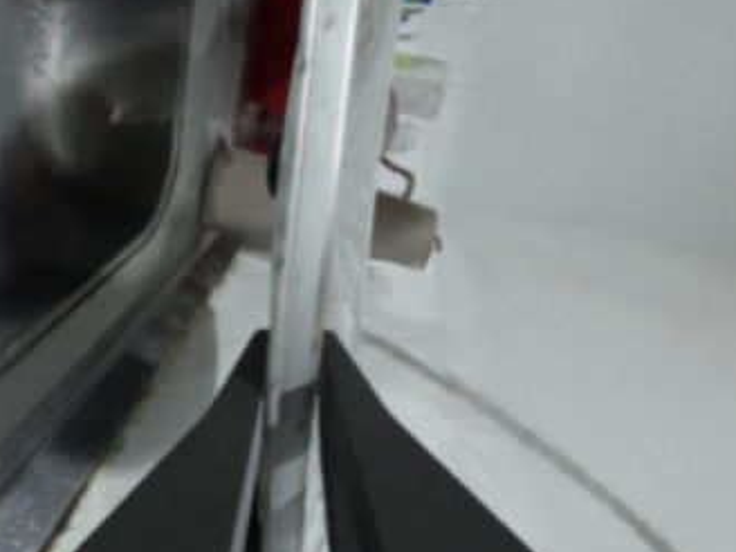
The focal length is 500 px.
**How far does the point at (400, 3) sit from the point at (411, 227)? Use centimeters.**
33.7 centimeters

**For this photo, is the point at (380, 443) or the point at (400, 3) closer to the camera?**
the point at (380, 443)

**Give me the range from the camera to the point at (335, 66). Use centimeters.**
7.6 centimeters

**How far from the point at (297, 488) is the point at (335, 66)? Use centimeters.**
7.7 centimeters

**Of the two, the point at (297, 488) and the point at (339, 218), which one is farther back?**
the point at (339, 218)

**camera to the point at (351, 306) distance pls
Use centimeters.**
34.1 centimeters

